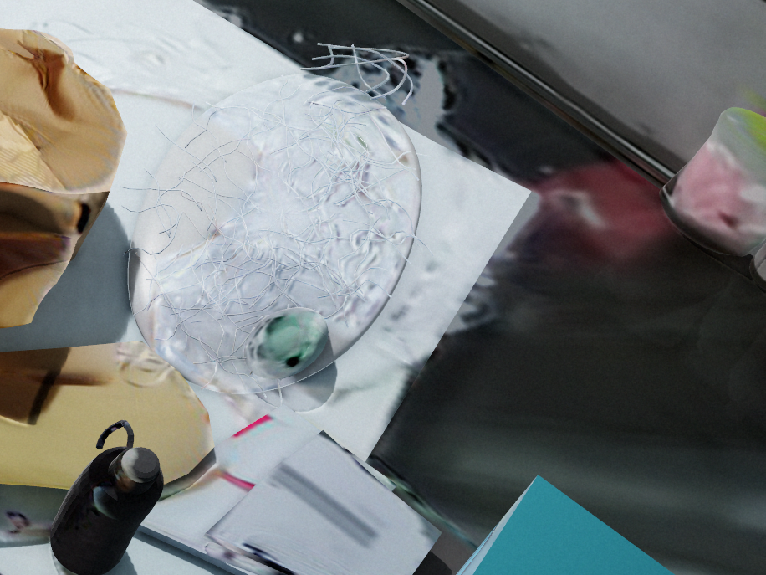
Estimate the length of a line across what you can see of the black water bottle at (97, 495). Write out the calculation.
Real size ≈ 9.2 cm
Opposite edges: (74, 482), (142, 521)
Apparent size = √((142 − 74)² + (521 − 482)²) = 78 px
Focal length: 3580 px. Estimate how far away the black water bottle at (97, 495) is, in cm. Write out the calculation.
Distance = focal length × real size ÷ apparent size = 3580 × 9.2 ÷ 78 = 422.3 cm
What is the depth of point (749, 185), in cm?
463.2
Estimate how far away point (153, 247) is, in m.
4.436
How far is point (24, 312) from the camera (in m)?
4.183
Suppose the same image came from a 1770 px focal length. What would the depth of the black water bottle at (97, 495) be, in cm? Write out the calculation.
Distance = focal length × real size ÷ apparent size = 1770 × 9.2 ÷ 78 = 208.8 cm
